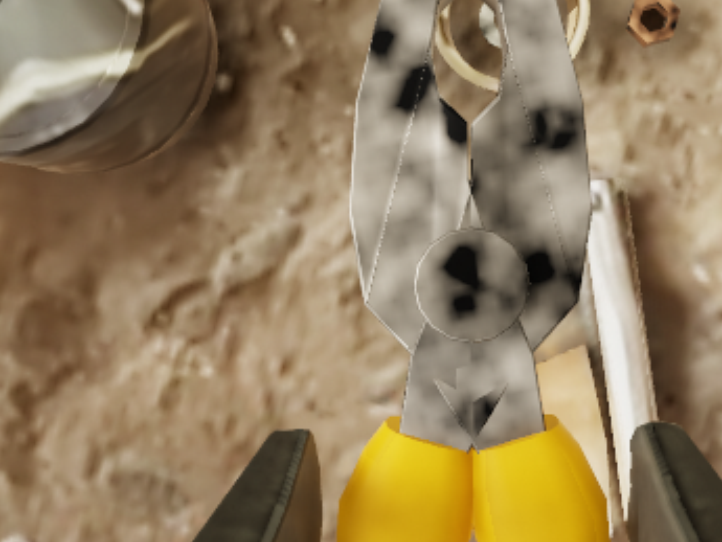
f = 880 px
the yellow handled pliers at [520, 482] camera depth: 97 mm.
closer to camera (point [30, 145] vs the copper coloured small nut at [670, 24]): Point [30, 145].
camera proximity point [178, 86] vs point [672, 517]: Point [672, 517].
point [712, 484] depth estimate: 87 mm.
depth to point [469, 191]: 96 mm.
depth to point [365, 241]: 98 mm.
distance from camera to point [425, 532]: 98 mm.
